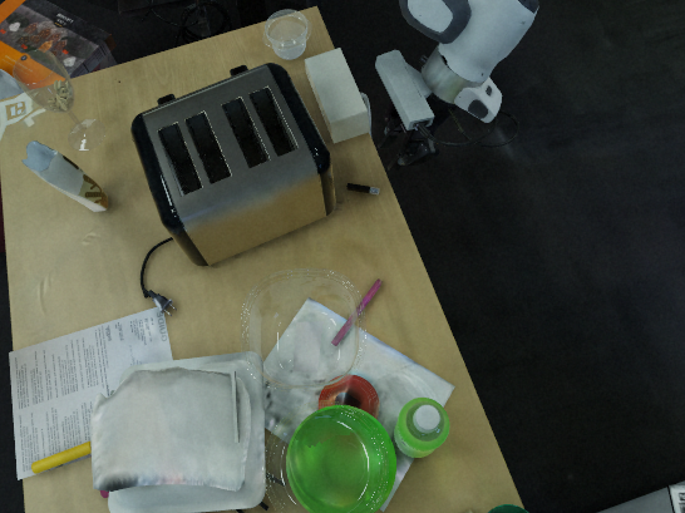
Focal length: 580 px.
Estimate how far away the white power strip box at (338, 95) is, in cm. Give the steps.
Actual size ≈ 18.2 cm
Opposite edges: (322, 54), (354, 136)
Size in the image = √((354 − 322)² + (136 − 54)²) = 88 px
Distance from the camera = focal length × actual size / size in the image = 580 × 18.2 / 88 = 120.0 cm
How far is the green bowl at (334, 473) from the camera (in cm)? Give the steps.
Actual size ≈ 17.4 cm
Opposite edges: (262, 467), (388, 467)
Size in the image = 388 − 262 = 126 px
Distance from the camera = focal length × actual size / size in the image = 580 × 17.4 / 126 = 80.1 cm
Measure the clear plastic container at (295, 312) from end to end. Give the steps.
Actual size ≈ 19.2 cm
Opposite edges: (239, 330), (366, 330)
Size in the image = 366 − 239 = 127 px
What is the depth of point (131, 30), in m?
2.319
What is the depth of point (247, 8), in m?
1.526
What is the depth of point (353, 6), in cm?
225.5
